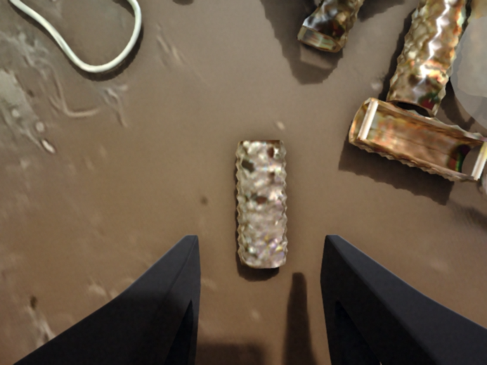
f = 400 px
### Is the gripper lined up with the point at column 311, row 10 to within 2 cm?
No

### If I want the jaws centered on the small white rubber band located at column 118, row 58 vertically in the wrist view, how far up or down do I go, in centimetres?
Moving 4 cm up aligns it.

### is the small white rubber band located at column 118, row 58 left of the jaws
Yes

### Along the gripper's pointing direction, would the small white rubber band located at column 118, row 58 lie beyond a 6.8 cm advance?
No

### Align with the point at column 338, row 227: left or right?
right

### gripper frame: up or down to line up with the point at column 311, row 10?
You'd move up.

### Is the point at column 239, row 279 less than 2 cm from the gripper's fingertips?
No

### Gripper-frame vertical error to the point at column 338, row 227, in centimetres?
It's 1 cm down.

